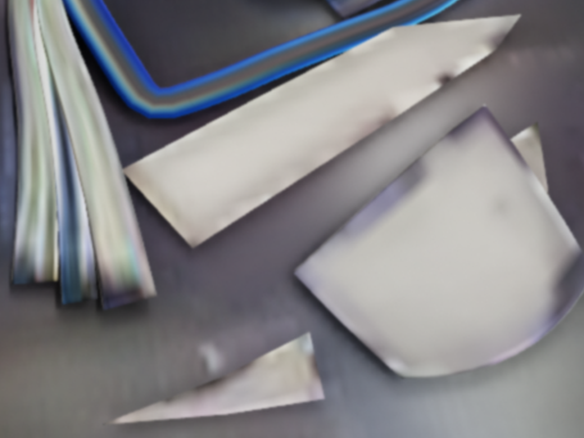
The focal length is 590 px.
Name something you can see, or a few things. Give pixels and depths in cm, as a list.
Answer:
- paper snippet [294,361]: 17.0 cm
- white paper scrap [279,132]: 20.4 cm

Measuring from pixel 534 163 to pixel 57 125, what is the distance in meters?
0.16

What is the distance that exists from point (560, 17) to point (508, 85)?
0.04 metres

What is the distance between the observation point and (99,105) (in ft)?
0.65

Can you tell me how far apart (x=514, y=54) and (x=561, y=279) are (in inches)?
3.70

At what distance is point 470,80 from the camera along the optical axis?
0.23 metres

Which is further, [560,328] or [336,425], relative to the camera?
[560,328]

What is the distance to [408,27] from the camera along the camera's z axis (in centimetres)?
23.2

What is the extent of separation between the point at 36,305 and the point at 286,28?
5.40 inches

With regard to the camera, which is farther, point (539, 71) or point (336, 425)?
point (539, 71)

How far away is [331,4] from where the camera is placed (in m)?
0.23

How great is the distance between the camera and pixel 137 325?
0.17 m

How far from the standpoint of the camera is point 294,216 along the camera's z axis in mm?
194

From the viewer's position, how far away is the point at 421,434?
166mm

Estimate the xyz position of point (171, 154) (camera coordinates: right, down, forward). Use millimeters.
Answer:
(-40, -21, 196)

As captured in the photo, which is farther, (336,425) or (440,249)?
(440,249)

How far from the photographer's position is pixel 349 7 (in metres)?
0.23

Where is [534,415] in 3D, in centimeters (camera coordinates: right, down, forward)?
(6.9, 5.6, 17.2)
